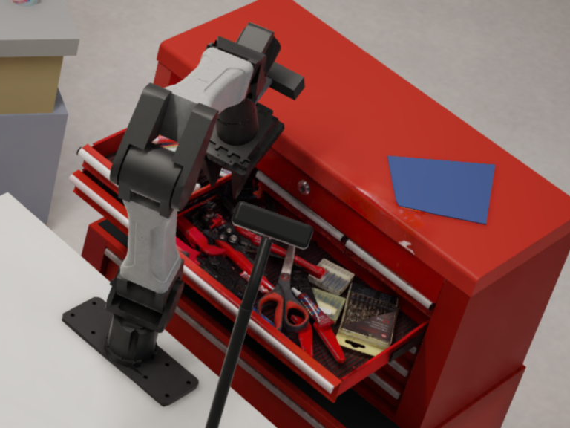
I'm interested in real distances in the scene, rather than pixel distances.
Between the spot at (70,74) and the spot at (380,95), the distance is 1.78 meters.
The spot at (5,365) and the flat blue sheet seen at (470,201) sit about 0.68 meters from each other.
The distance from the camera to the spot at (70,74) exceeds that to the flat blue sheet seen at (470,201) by 1.81 meters.
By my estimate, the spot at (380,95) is 2.92 meters from the camera.
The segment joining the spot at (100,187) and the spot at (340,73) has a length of 0.40 meters.
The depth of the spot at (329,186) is 2.77 meters.
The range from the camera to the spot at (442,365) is 2.75 meters.
